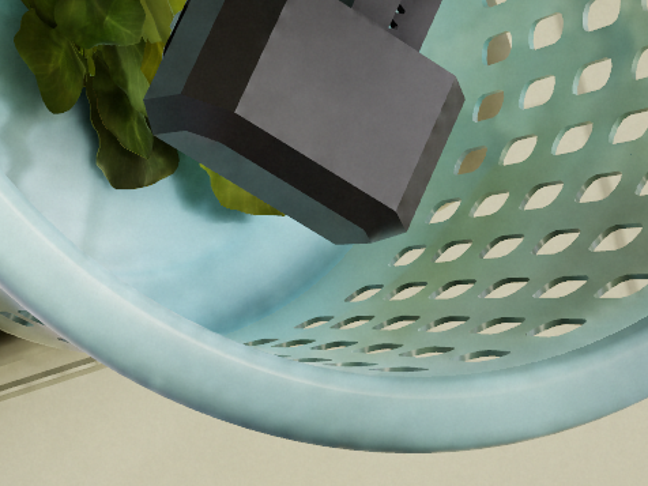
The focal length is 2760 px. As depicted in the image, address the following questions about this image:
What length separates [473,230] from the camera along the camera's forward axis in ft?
2.625

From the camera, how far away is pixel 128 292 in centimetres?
59.4

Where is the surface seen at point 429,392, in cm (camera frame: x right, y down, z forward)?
(2.3, 3.3, 61.5)

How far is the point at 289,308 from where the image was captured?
0.858m

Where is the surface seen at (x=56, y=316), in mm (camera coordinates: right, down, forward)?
(-57, 16, 592)

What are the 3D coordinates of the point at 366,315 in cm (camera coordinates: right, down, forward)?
(1.2, 2.1, 78.9)

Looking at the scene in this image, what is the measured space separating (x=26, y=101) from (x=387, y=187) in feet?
0.947

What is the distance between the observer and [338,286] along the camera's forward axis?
84.8cm

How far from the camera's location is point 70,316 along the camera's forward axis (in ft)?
1.942

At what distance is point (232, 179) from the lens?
59.9 cm

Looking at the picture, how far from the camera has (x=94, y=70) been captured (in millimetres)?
842

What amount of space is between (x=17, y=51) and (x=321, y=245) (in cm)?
11.6

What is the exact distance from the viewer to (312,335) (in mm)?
788

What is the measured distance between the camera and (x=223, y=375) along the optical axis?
1.969ft
